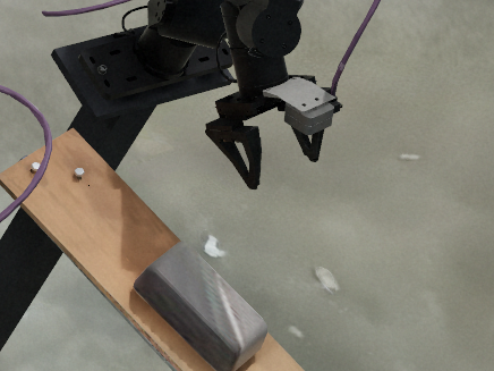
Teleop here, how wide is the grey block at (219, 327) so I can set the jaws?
0.08 metres

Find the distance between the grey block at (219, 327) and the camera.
3.64 metres

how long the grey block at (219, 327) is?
0.15 metres

